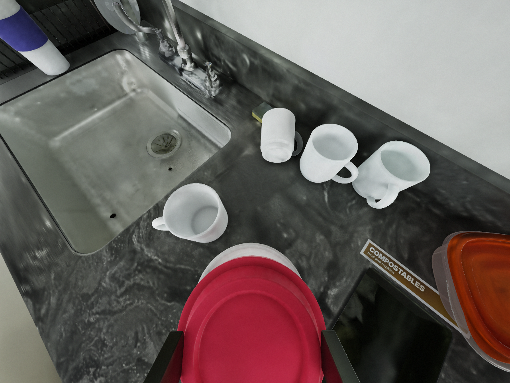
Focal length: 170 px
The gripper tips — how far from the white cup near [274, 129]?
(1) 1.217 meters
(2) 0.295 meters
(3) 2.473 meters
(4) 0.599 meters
2
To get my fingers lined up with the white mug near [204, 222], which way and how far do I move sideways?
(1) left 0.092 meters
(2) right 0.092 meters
1
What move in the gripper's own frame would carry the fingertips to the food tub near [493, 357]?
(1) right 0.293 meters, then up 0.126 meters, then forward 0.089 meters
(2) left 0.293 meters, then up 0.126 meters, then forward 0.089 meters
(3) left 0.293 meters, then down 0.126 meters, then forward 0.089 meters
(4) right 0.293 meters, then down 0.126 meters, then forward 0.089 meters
4
